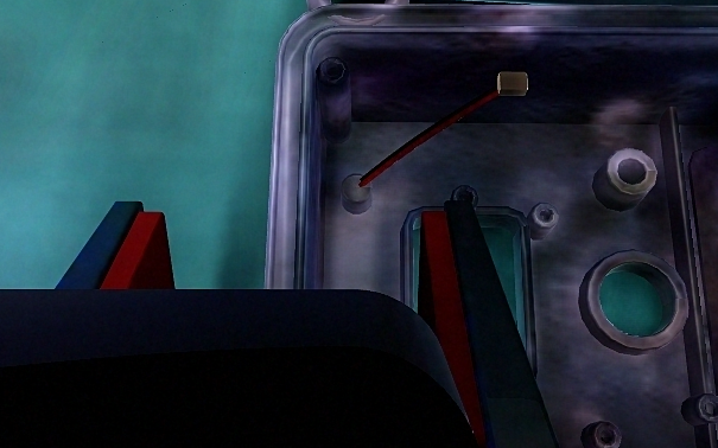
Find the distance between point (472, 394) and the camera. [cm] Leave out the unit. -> 7.2
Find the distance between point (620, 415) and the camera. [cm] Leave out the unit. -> 14.4
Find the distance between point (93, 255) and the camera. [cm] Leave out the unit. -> 9.1
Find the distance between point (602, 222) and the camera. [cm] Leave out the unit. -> 15.5
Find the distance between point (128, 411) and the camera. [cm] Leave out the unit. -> 2.7
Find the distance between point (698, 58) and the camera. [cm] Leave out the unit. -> 14.0
